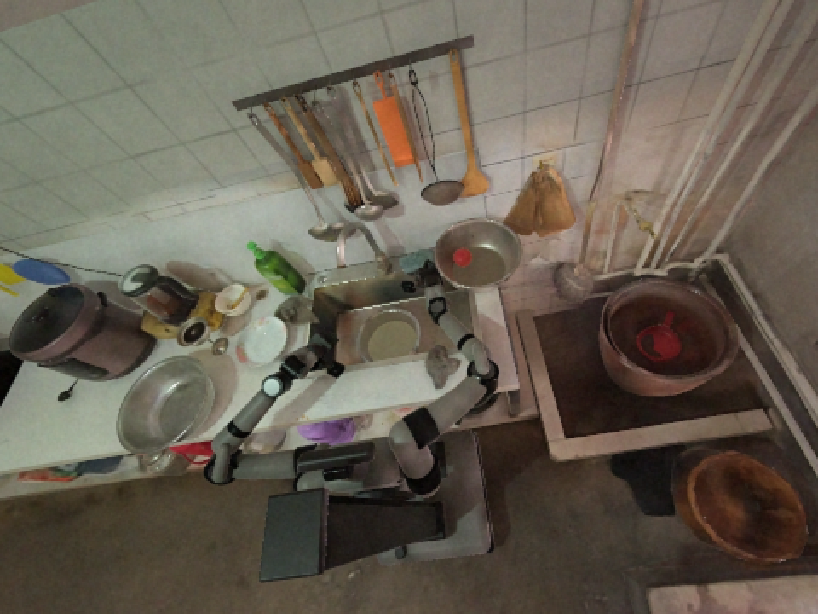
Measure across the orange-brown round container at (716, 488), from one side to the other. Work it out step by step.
True size ≈ 36.0 cm
Edges: (719, 549), (758, 460)
Size in pixels = √((758 − 719)² + (549 − 460)²) = 97 px
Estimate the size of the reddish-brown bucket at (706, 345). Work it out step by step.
True size ≈ 50.4 cm
Edges: (669, 278), (669, 395)
Size in pixels = 395 − 278 = 117 px
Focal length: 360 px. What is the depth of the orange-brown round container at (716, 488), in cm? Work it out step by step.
Depth = focal length × true size ÷ size in pixels = 360 × 36.0 ÷ 97 = 133.6 cm
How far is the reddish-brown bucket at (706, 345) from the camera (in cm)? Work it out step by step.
Depth = focal length × true size ÷ size in pixels = 360 × 50.4 ÷ 117 = 155.1 cm
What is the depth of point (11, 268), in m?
1.25
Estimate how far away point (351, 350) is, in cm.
149.5
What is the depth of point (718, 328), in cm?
150.1
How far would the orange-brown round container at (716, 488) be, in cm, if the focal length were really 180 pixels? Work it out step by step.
Depth = focal length × true size ÷ size in pixels = 180 × 36.0 ÷ 97 = 66.8 cm
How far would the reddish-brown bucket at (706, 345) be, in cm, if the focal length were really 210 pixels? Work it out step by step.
Depth = focal length × true size ÷ size in pixels = 210 × 50.4 ÷ 117 = 90.5 cm
